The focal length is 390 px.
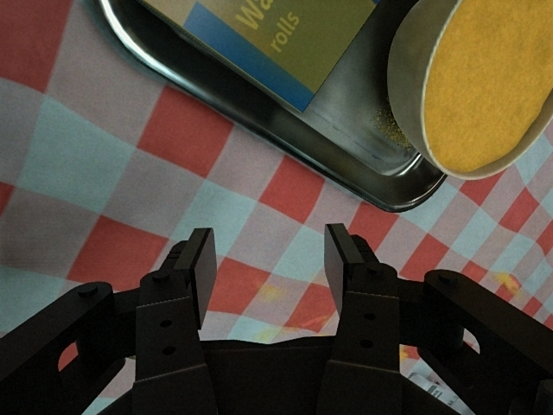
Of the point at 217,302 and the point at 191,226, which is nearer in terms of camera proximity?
the point at 191,226

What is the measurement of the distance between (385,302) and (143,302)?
5.9cm

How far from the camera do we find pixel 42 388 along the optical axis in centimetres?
8.3

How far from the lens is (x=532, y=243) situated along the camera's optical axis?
0.41 meters

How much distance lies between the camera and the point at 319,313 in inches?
12.32

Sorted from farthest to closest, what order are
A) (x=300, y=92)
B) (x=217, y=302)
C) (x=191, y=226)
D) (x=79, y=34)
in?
(x=217, y=302) → (x=191, y=226) → (x=300, y=92) → (x=79, y=34)

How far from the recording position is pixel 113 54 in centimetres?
17.4

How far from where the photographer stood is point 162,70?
0.550 feet

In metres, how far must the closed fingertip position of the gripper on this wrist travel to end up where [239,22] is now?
0.10

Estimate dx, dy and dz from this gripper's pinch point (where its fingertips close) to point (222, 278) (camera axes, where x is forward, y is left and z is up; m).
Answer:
(0.104, 0.033, -0.029)

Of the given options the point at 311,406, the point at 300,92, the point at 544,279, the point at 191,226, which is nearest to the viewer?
the point at 311,406

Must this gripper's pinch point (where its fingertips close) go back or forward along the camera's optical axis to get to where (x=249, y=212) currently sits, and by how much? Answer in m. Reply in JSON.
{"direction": "forward", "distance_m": 0.090}

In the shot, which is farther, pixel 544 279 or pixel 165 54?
pixel 544 279

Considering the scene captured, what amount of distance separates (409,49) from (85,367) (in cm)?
19.3

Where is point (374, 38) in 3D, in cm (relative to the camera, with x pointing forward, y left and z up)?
(22.5, -5.7, 9.9)

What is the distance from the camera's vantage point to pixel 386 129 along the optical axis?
0.26m

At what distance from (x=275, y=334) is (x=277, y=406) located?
242 mm

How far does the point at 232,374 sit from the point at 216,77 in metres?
0.15

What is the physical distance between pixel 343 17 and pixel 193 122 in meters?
0.09

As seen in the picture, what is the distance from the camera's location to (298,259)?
0.28m

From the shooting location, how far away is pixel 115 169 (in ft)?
0.64

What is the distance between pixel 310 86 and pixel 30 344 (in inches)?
6.28

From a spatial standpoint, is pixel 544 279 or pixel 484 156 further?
pixel 544 279

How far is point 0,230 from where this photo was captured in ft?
0.61

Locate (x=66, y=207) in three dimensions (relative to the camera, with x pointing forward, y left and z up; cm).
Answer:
(19.3, 10.5, 0.0)

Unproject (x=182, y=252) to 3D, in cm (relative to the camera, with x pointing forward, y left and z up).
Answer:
(12.8, 3.1, -1.5)

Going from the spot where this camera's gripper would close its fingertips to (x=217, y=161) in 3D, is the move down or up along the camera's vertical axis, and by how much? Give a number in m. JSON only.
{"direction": "up", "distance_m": 0.044}
